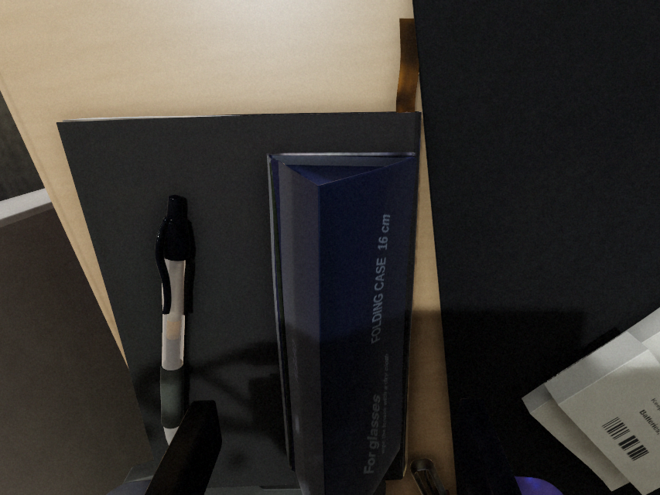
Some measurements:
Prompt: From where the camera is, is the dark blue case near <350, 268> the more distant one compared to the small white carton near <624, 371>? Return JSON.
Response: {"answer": false}

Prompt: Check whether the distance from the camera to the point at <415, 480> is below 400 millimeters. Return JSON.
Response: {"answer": true}

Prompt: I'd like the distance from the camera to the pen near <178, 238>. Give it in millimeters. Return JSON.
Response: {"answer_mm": 168}

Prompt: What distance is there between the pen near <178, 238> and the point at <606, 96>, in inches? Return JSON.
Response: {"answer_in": 7.6}

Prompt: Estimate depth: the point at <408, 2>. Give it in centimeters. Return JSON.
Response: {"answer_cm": 15.3}

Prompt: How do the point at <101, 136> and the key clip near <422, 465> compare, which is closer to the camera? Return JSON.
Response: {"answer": "point at <101, 136>"}

